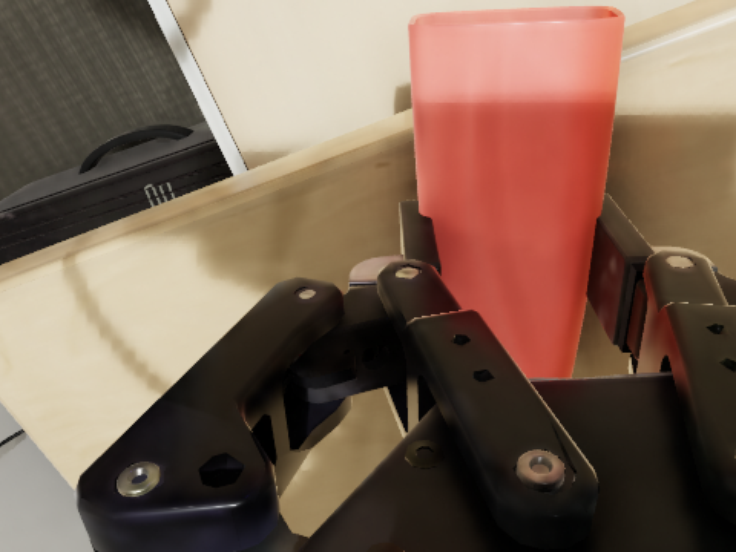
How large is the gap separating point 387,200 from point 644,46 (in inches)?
2.89

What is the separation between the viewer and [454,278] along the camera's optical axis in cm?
15.9

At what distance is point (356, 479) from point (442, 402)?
15.3cm

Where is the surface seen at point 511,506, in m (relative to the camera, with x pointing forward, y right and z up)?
(0.069, 0.015, -0.025)

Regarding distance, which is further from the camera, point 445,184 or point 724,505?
point 445,184

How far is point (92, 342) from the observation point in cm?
21.6

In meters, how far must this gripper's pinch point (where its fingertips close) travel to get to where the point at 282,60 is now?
0.117

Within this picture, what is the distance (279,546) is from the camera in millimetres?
82

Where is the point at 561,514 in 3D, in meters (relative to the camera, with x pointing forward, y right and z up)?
(0.068, 0.020, -0.025)

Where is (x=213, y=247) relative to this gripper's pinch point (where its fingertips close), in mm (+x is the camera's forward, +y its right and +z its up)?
(24, -79, -3)

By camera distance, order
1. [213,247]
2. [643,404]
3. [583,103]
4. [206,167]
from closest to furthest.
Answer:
[643,404], [583,103], [213,247], [206,167]

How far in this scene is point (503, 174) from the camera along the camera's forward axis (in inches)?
5.67

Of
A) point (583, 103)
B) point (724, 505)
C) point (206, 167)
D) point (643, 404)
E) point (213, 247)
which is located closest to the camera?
point (724, 505)

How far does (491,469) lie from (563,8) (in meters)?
0.110

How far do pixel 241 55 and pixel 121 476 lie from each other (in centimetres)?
19.2

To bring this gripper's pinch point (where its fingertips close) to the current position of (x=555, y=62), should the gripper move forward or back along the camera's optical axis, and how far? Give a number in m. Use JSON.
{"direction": "back", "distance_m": 0.038}

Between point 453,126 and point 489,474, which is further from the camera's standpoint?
point 453,126

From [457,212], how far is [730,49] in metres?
0.074

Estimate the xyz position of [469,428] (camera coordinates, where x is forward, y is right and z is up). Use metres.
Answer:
(0.079, 0.012, -0.019)

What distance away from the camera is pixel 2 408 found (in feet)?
3.677

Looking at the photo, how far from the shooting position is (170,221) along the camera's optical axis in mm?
191

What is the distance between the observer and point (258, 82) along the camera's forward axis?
0.803 feet

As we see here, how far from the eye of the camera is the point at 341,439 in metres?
0.223

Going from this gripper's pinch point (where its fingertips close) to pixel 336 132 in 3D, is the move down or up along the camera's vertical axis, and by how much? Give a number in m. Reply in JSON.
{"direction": "up", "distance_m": 0.043}

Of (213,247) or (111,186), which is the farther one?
(111,186)

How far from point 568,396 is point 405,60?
0.556 feet

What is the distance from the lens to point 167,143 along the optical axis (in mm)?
900
